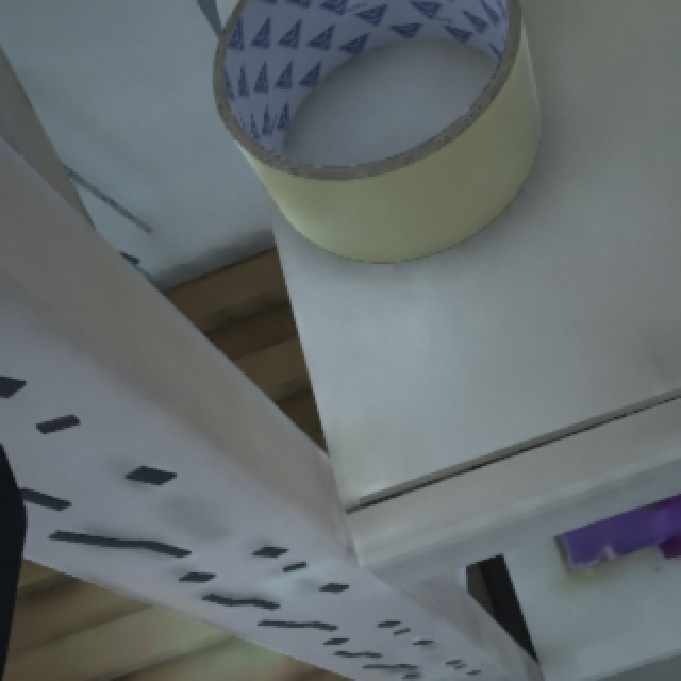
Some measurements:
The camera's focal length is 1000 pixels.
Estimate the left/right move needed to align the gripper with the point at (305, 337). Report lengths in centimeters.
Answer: It's 3 centimeters to the left.
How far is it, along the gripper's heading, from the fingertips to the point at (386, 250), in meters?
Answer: Close to 0.15 meters.
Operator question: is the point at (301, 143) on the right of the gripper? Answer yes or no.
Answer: no
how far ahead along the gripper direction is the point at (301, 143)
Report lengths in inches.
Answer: Estimated 8 inches.
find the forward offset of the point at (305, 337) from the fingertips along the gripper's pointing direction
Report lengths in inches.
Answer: Something like 5 inches.
